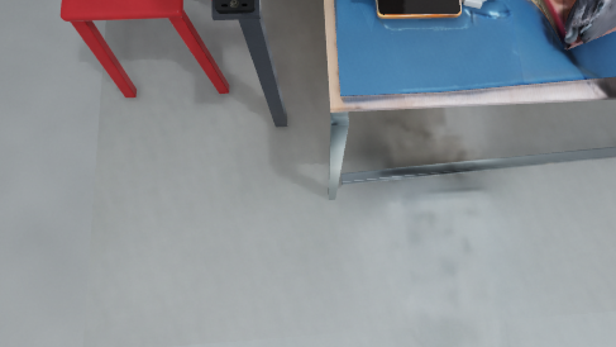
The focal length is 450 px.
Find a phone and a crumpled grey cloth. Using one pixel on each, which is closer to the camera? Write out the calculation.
Phone: pixel (421, 5), depth: about 80.5 cm
Crumpled grey cloth: pixel (602, 8), depth: about 70.7 cm
Comparison: 70.7 < 80.5
Closer to the camera: crumpled grey cloth
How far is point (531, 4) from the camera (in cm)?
83.2
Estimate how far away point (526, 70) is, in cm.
79.8
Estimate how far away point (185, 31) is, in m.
1.301
